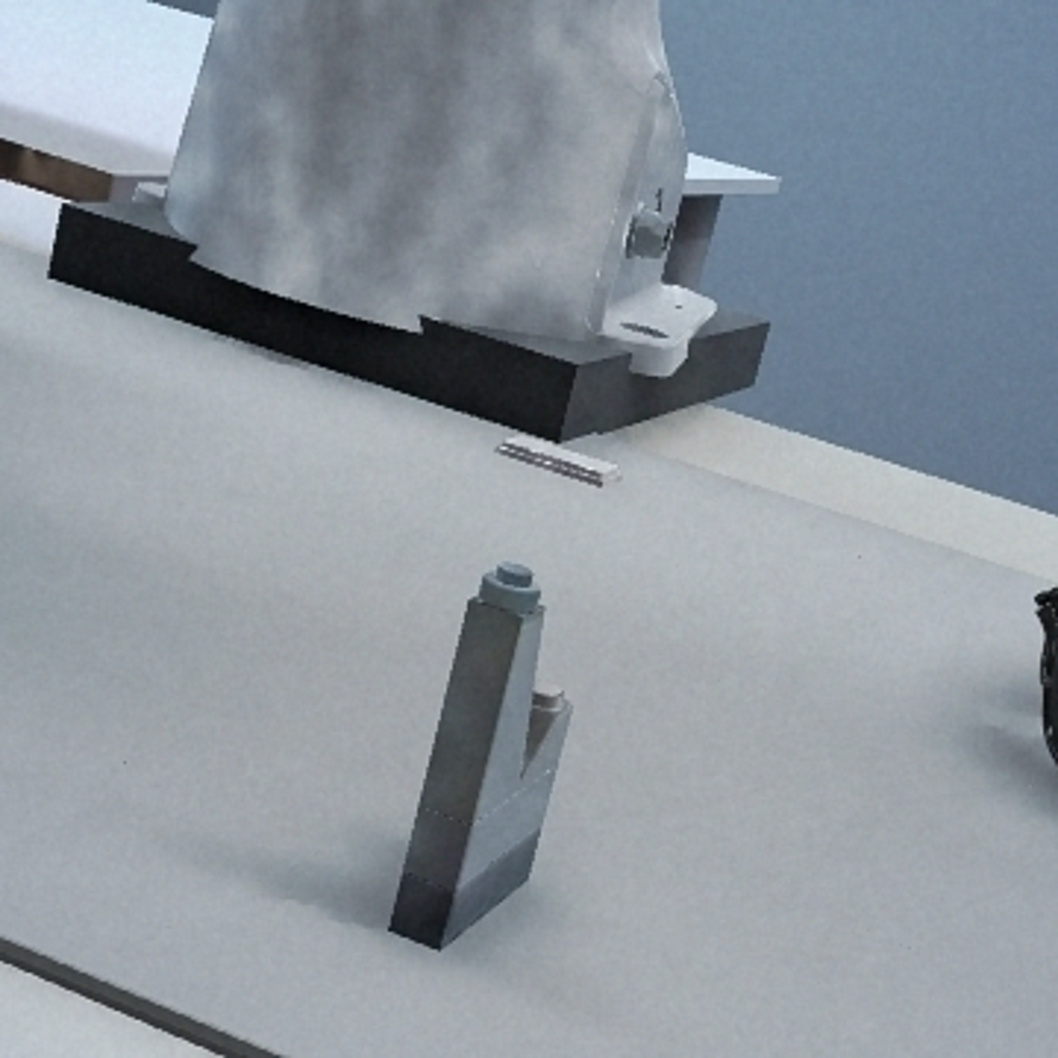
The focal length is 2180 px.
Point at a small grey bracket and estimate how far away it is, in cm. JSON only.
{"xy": [483, 821], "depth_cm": 28.6}
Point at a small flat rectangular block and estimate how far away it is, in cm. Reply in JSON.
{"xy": [580, 468], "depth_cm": 57.3}
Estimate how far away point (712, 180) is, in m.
1.918
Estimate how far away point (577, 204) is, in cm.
63.3
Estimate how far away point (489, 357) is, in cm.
61.2
